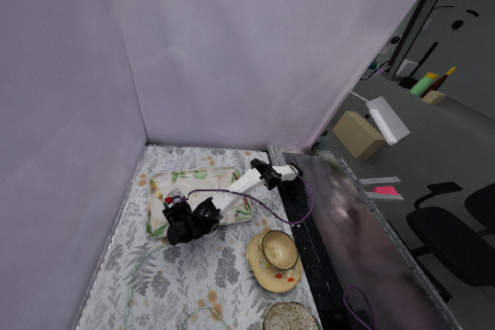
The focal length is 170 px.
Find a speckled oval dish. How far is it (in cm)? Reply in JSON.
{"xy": [293, 327], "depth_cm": 51.9}
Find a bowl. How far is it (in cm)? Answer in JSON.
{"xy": [280, 253], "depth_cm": 64.3}
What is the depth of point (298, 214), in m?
0.802
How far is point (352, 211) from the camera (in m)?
0.865
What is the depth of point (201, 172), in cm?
87.2
